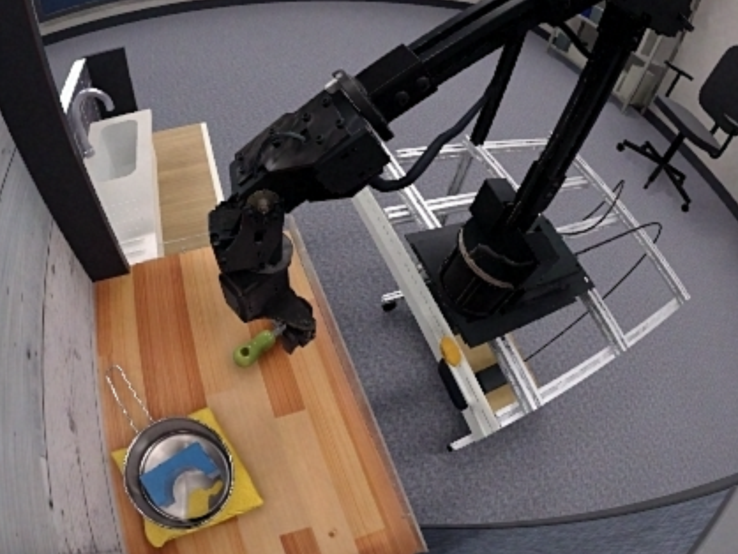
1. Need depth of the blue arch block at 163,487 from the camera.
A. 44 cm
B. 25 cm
B. 25 cm
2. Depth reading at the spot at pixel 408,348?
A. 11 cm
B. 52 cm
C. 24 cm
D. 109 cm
D. 109 cm
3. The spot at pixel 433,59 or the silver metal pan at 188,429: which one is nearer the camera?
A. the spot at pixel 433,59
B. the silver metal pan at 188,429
A. the spot at pixel 433,59
